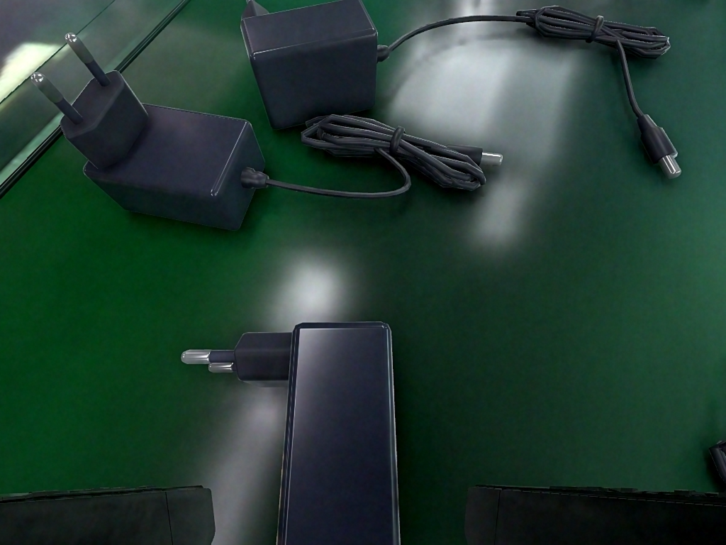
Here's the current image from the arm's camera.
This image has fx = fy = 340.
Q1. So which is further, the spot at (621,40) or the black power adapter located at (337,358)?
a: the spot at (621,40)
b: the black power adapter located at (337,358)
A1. a

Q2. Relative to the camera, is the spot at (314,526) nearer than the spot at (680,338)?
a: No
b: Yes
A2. b

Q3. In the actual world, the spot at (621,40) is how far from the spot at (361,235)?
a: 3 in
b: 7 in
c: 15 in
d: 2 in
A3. b

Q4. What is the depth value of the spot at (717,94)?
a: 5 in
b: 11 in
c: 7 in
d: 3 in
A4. c

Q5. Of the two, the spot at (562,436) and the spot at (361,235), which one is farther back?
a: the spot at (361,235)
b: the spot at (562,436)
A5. a

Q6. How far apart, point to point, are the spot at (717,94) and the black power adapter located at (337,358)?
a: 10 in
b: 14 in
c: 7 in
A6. a

